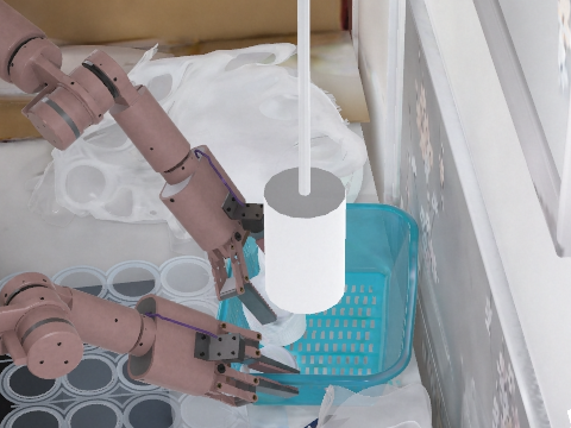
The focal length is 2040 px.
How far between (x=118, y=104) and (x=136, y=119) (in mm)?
33

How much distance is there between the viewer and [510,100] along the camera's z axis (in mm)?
1682

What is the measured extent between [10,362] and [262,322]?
29.1 centimetres

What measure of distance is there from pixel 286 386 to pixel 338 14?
2.465 ft

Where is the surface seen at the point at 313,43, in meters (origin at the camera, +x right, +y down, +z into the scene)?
(0.038, -0.230, 2.748)

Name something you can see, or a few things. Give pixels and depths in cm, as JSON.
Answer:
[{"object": "blue plastic basket", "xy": [386, 237], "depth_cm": 237.3}]

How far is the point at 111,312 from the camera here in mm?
2013

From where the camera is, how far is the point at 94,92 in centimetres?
210.9

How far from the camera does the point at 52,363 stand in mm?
1915

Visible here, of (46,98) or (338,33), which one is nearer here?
(46,98)

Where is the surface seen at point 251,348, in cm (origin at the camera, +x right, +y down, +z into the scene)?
(-3.6, 14.1, 213.4)

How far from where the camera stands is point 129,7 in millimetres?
2722

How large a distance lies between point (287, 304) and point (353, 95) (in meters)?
1.57

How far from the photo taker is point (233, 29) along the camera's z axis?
9.030 ft

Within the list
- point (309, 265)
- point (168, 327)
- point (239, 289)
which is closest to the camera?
point (309, 265)

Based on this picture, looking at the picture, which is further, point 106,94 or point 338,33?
point 338,33

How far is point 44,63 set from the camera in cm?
213.1

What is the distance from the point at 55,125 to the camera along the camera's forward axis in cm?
209.4
